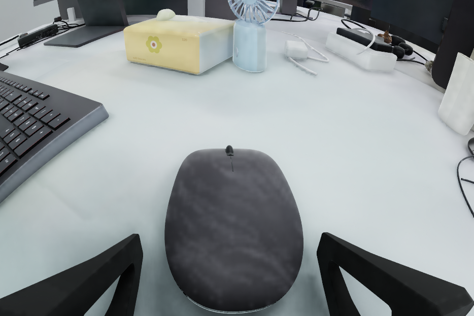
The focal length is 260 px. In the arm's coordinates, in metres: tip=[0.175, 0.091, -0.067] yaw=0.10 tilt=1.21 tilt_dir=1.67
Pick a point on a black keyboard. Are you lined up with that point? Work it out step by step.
Black keyboard: pixel (3, 154)
Spot straight below the gripper: (230, 258)
Error right in the image ~ -0.191 m
Error up in the image ~ 0.073 m
Image right, in the arm's axes = (cos(yaw), sin(yaw)) = (cos(0.10), sin(0.10)) = (0.995, 0.100)
Image up, in the arm's axes = (-sin(yaw), cos(yaw)) = (-0.100, 0.995)
Move = error right * image right + error up * image up = -0.191 * (0.995, 0.100) + 0.073 * (-0.100, 0.995) = (-0.197, 0.054) m
New position = tip + move = (0.175, 0.091) + (-0.197, 0.054) = (-0.022, 0.145) m
Distance to move = sqrt((-0.197)**2 + 0.054**2) = 0.204 m
Lined up (within 0.02 m)? 0.204 >= 0.02, so no
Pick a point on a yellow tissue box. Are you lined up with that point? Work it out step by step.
Yellow tissue box: pixel (213, 40)
Spot straight below the gripper: (230, 258)
Error right in the image ~ -0.010 m
Error up in the image ~ 0.249 m
Image right, in the arm's axes = (cos(yaw), sin(yaw)) = (cos(0.10), sin(0.10)) = (0.995, 0.100)
Image up, in the arm's axes = (-sin(yaw), cos(yaw)) = (-0.100, 0.995)
Move = error right * image right + error up * image up = -0.010 * (0.995, 0.100) + 0.249 * (-0.100, 0.995) = (-0.035, 0.247) m
New position = tip + move = (0.175, 0.091) + (-0.035, 0.247) = (0.140, 0.338) m
Distance to move = sqrt((-0.035)**2 + 0.247**2) = 0.249 m
Lined up (within 0.02 m)? 0.249 >= 0.02, so no
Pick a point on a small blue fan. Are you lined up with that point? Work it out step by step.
Small blue fan: pixel (247, 51)
Spot straight below the gripper: (230, 258)
Error right in the image ~ 0.030 m
Error up in the image ~ 0.242 m
Image right, in the arm's axes = (cos(yaw), sin(yaw)) = (cos(0.10), sin(0.10)) = (0.995, 0.100)
Image up, in the arm's axes = (-sin(yaw), cos(yaw)) = (-0.100, 0.995)
Move = error right * image right + error up * image up = 0.030 * (0.995, 0.100) + 0.242 * (-0.100, 0.995) = (0.006, 0.244) m
New position = tip + move = (0.175, 0.091) + (0.006, 0.244) = (0.181, 0.335) m
Distance to move = sqrt(0.006**2 + 0.244**2) = 0.244 m
Lined up (within 0.02 m)? 0.244 >= 0.02, so no
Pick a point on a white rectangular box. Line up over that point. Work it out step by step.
White rectangular box: pixel (381, 59)
Spot straight below the gripper: (230, 258)
Error right in the image ~ 0.267 m
Error up in the image ~ 0.316 m
Image right, in the arm's axes = (cos(yaw), sin(yaw)) = (cos(0.10), sin(0.10)) = (0.995, 0.100)
Image up, in the arm's axes = (-sin(yaw), cos(yaw)) = (-0.100, 0.995)
Move = error right * image right + error up * image up = 0.267 * (0.995, 0.100) + 0.316 * (-0.100, 0.995) = (0.234, 0.341) m
New position = tip + move = (0.175, 0.091) + (0.234, 0.341) = (0.409, 0.432) m
Distance to move = sqrt(0.234**2 + 0.341**2) = 0.414 m
Lined up already (within 0.02 m)? 0.414 >= 0.02, so no
